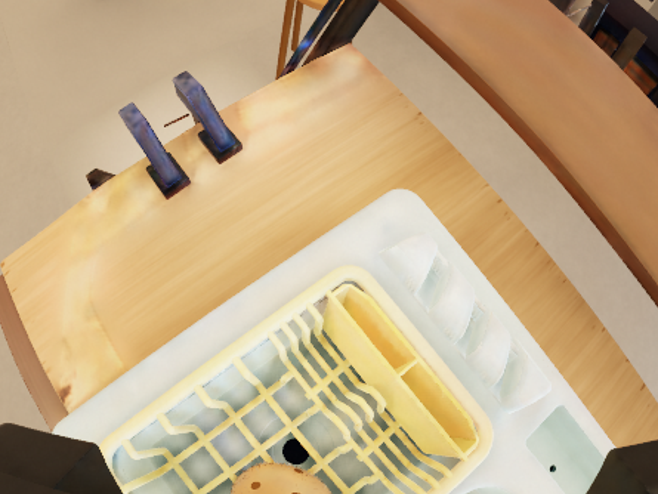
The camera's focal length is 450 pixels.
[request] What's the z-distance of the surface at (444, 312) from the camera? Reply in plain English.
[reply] The camera sees the surface at (444, 312) at a depth of 224 millimetres.
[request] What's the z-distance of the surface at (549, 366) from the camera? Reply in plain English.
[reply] The camera sees the surface at (549, 366) at a depth of 230 millimetres.
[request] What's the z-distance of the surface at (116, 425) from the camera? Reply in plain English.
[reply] The camera sees the surface at (116, 425) at a depth of 205 millimetres.
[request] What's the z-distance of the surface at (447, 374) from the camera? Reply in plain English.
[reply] The camera sees the surface at (447, 374) at a depth of 219 millimetres.
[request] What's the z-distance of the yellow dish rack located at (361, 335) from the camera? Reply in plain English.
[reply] The camera sees the yellow dish rack located at (361, 335) at a depth of 224 millimetres.
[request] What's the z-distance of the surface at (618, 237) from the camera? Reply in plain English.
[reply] The camera sees the surface at (618, 237) at a depth of 250 millimetres.
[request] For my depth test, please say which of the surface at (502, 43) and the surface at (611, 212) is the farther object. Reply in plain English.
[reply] Of the pair the surface at (502, 43) and the surface at (611, 212), the one farther out is the surface at (502, 43).
